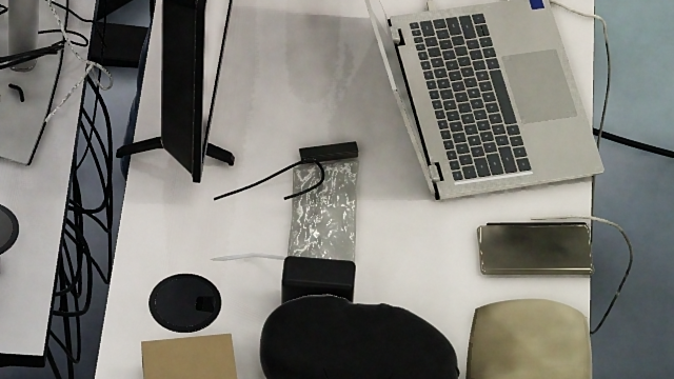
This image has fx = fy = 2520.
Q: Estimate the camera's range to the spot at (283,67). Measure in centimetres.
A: 341
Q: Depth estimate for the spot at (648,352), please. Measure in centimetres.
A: 409
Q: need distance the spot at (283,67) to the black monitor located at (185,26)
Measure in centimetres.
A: 39
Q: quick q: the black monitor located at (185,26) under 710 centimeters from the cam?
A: yes
